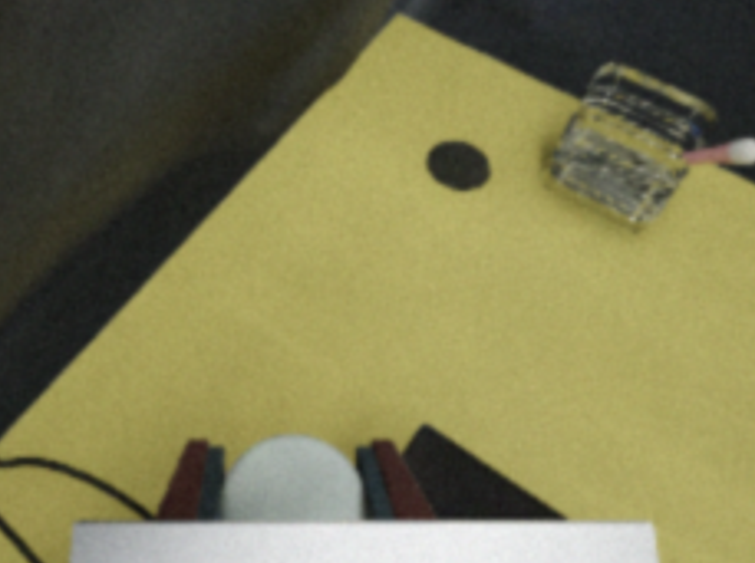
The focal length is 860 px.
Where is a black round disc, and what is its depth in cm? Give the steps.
Position in the image: (459, 172)
Opposite edges: (425, 166), (490, 166)
Size in the image = 490 − 425 = 65 px
Physical size ≈ 6.1 cm
Depth = focal length × physical size ÷ size in the image = 860 × 6.1 ÷ 65 = 80.7 cm
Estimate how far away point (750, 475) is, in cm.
62.6
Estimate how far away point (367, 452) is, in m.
0.161
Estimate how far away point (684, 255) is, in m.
0.746
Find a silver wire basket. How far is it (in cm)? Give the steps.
Position in the image: (618, 209)
Opposite edges: (596, 213), (662, 82)
Size in the image = √((662 − 596)² + (213 − 82)²) = 147 px
Physical size ≈ 12.4 cm
Depth = focal length × physical size ÷ size in the image = 860 × 12.4 ÷ 147 = 72.5 cm
